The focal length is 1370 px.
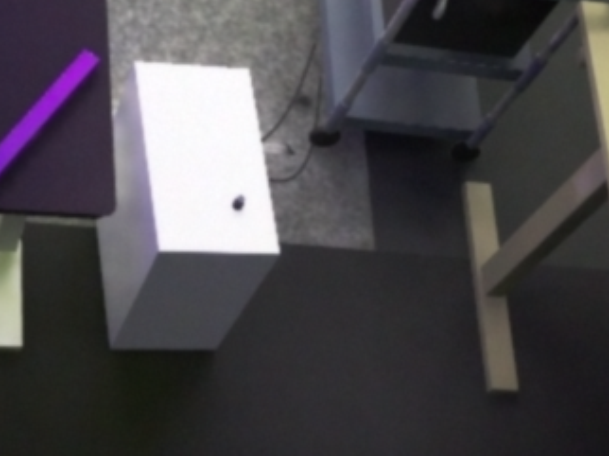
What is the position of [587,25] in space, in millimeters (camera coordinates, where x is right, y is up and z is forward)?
(573, 410, 2803)

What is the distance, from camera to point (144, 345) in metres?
2.991

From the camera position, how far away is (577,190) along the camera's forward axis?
292.7 centimetres

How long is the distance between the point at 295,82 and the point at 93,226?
0.685 meters

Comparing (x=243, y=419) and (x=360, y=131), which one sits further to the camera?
(x=360, y=131)

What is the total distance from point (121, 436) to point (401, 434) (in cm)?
64.7

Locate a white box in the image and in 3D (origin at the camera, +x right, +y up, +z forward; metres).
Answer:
(176,288), at (-0.255, -0.121, 2.732)

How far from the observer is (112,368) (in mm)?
2973

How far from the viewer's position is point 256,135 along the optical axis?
2746 millimetres

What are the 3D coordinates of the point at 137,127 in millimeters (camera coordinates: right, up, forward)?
(-333, 199, 2720)

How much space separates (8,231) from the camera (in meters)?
2.904

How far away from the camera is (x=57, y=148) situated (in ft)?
7.626

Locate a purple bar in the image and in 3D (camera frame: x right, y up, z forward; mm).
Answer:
(21, 140), at (-471, 145, 2273)

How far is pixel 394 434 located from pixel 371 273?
0.402 meters

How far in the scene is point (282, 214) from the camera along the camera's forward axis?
3284 millimetres

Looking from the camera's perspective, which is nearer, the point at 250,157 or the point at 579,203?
the point at 250,157

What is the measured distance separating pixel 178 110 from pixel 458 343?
0.974 meters

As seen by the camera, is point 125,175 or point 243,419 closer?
point 125,175

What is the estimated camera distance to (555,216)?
9.887ft
